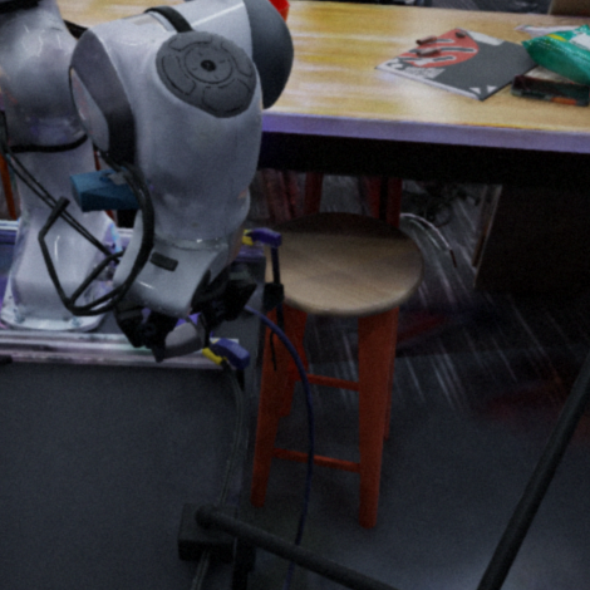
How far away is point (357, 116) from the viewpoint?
1.25 meters

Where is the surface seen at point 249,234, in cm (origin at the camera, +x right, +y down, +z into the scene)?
(-7.3, -9.7, 118.8)

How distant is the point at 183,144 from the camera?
1.642 ft

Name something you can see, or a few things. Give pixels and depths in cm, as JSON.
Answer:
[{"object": "dark smartphone", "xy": [563, 92], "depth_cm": 131.9}, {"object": "wooden stool", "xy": [368, 290], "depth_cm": 137.8}]

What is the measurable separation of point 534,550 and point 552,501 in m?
0.15

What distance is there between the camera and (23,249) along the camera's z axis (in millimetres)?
1043

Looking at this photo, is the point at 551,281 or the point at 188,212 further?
the point at 551,281

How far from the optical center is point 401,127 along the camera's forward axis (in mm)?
1246

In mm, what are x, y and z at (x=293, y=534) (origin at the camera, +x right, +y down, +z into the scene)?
(-4, 547, 1720)

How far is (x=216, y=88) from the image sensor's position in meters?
0.49

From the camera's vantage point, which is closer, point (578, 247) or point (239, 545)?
point (239, 545)

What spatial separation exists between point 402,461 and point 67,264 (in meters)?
1.13

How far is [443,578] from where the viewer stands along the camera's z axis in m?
1.65

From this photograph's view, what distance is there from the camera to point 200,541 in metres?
0.78

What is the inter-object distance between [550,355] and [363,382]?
95.0 cm

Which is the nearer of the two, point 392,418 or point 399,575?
point 399,575

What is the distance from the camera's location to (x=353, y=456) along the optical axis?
6.229 feet

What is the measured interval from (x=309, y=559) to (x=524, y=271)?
183.3 centimetres
